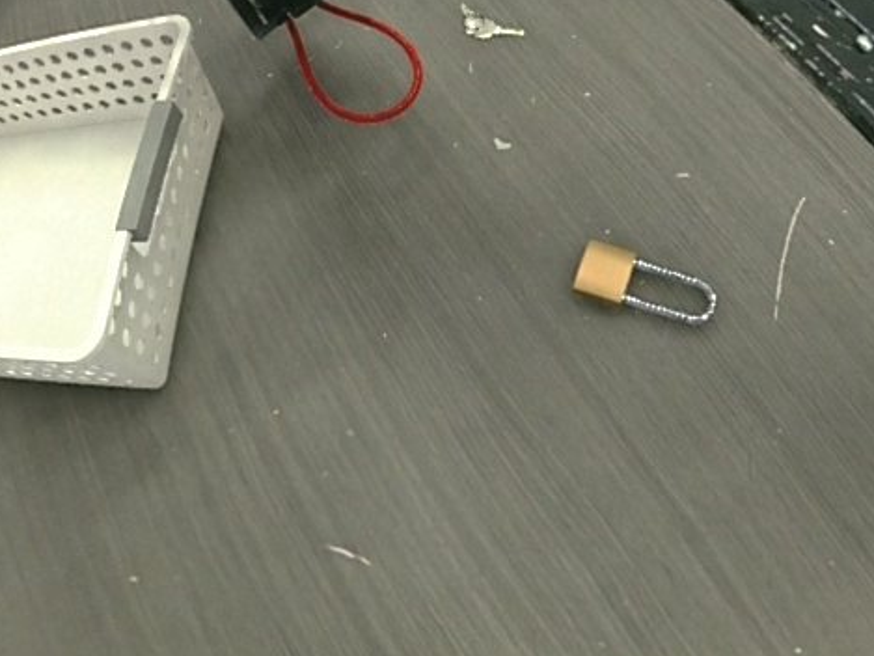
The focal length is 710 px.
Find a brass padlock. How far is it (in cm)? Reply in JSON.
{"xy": [595, 284], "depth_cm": 35.5}
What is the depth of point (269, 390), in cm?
35.7
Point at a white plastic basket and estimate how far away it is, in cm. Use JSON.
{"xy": [47, 276], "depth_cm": 39.7}
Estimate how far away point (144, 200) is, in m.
0.316
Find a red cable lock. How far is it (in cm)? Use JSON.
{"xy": [414, 64], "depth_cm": 37.9}
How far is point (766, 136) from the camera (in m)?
0.400
